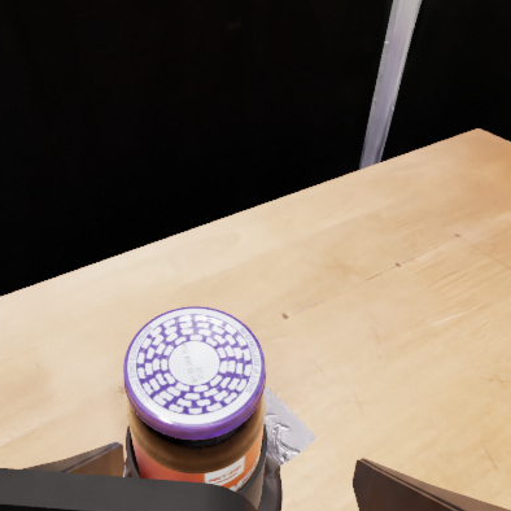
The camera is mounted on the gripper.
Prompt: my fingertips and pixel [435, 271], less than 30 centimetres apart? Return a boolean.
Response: false

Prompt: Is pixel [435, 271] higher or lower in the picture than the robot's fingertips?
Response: higher

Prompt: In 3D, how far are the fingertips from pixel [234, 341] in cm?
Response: 7.4

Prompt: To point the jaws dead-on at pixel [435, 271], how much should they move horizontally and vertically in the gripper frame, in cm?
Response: right: 19.7 and down: 8.4

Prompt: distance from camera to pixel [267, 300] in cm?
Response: 41.3

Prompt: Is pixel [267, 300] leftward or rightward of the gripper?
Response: right

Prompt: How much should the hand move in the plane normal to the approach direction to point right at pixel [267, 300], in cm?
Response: right: 3.5 and down: 9.8

